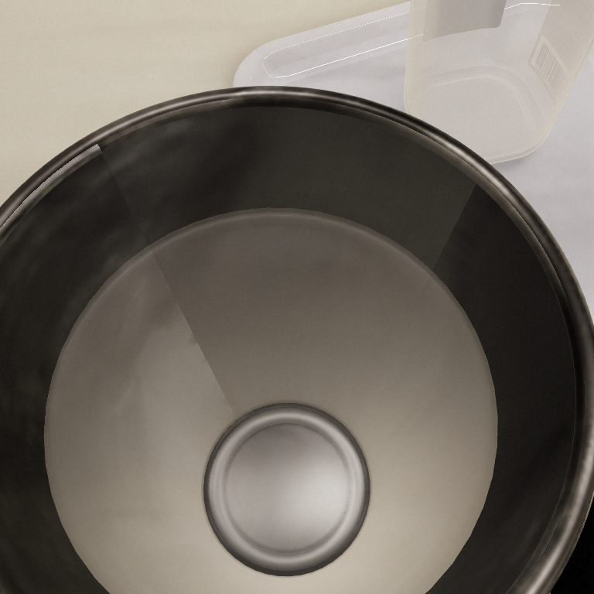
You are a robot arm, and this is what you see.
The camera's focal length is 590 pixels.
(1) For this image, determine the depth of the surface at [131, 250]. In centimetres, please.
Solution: around 11.5 cm
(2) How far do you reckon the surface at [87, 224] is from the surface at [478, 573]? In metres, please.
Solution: around 0.082 m
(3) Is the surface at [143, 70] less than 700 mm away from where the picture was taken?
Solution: yes
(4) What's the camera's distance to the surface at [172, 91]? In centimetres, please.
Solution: around 29.0 cm
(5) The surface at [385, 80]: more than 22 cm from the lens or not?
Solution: yes
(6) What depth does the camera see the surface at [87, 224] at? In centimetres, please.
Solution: around 10.2 cm
